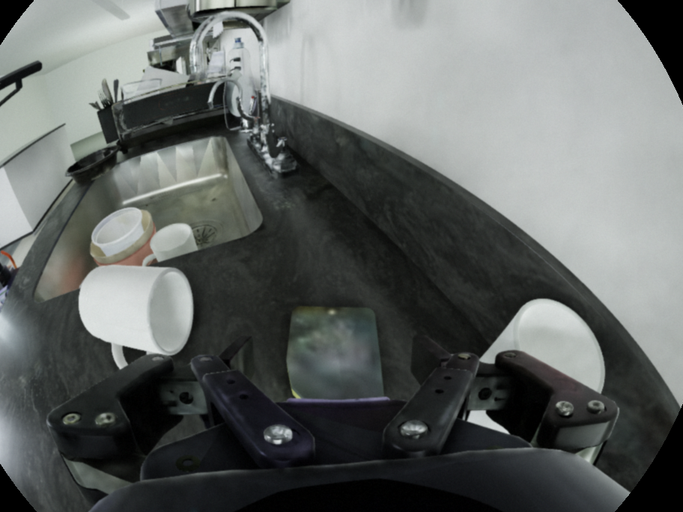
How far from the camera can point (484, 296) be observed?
0.21m

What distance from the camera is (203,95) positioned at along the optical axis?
2.026ft

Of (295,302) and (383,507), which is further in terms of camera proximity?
(295,302)

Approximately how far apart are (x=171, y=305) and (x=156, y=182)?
629 millimetres

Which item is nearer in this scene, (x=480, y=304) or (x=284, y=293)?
(x=480, y=304)

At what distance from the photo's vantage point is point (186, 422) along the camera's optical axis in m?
0.14

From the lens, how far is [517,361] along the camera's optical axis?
0.08 meters

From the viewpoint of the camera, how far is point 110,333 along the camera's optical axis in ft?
0.47

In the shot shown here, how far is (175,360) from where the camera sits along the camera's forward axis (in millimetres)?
181

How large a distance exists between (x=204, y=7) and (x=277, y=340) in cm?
57.7

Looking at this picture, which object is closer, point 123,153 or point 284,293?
point 284,293

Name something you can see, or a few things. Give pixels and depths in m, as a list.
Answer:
- tap spout (264,80): 0.398 m
- round black dish (90,168): 0.414 m
- white mug (109,302): 0.141 m
- black dish rack (183,106): 0.605 m

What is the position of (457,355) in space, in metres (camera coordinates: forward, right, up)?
(0.092, 0.046, -0.038)

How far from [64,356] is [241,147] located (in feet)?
1.77

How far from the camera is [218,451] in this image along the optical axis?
0.04 m

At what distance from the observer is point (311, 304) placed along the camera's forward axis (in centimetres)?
24.0

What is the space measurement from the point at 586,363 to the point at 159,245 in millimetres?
571

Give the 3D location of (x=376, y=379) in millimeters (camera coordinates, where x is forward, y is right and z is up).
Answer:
(169, 25, -85)
